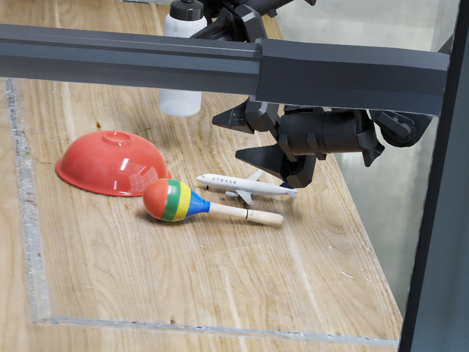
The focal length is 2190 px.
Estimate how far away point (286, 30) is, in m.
3.883
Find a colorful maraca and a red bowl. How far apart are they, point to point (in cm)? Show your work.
Colorful maraca: pixel (168, 207), depth ≈ 294.8 cm
Red bowl: pixel (101, 162), depth ≈ 304.2 cm
Offset in the image plane ≈ 11.1 cm
Depth offset = 304.2 − 294.8 = 9.4 cm
Straight-line distance = √(offset in the image plane² + depth offset²) = √(11.1² + 9.4²) = 14.5 cm
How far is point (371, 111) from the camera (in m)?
2.870
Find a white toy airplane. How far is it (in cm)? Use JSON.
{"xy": [232, 183], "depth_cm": 308.4}
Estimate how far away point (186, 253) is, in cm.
289.3
